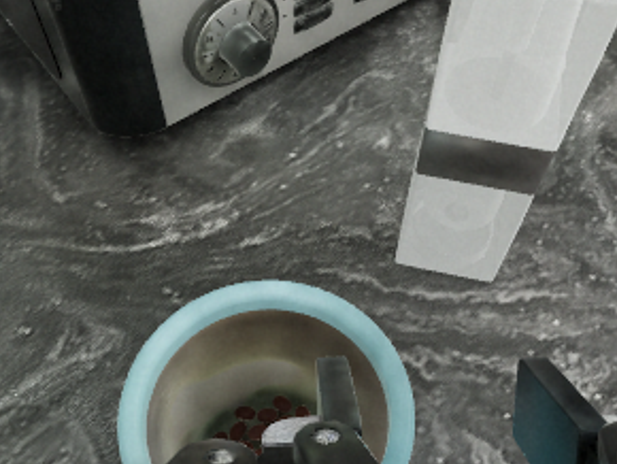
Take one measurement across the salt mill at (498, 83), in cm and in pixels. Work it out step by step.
True size ≈ 4.6 cm
Edges: (436, 69), (578, 102)
Size in pixels = √((578 - 436)² + (102 - 69)²) = 146 px
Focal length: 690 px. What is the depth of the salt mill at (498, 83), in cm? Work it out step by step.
Distance from the camera = focal length × true size / size in pixels = 690 × 4.6 / 146 = 21.7 cm
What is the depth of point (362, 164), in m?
0.352
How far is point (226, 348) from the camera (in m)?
0.237
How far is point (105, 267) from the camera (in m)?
0.320
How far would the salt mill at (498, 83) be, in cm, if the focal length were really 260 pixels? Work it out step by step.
Distance from the camera = focal length × true size / size in pixels = 260 × 4.6 / 146 = 8.2 cm
